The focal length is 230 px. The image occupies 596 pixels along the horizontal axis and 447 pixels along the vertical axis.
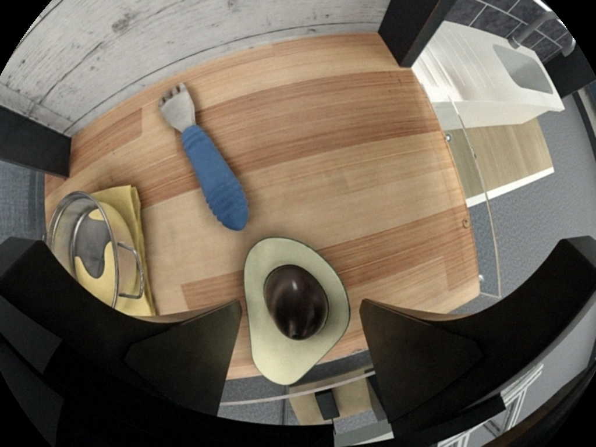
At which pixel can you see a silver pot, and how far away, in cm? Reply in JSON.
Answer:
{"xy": [84, 243], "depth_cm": 13.3}

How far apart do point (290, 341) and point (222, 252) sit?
0.07 metres

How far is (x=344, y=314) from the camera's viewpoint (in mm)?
116

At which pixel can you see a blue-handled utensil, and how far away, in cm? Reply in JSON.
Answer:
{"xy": [202, 154], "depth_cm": 13.5}

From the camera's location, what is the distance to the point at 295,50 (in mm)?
150

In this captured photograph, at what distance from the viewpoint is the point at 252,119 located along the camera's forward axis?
147mm

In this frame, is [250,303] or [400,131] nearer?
[250,303]

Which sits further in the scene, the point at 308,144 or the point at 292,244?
the point at 308,144

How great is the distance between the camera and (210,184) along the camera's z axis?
0.13 meters

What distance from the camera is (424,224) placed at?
14.5 centimetres

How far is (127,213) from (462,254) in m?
0.25

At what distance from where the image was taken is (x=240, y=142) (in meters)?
0.15

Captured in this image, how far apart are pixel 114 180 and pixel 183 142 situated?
2.94 inches

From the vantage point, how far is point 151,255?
14.2 cm

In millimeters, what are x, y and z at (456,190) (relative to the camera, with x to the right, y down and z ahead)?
(123, -25, 147)

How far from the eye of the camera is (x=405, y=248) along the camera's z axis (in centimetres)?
14.4

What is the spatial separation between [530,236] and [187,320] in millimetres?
1437

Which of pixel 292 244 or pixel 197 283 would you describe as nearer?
pixel 292 244

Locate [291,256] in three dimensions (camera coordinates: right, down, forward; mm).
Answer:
(-4, 18, 121)
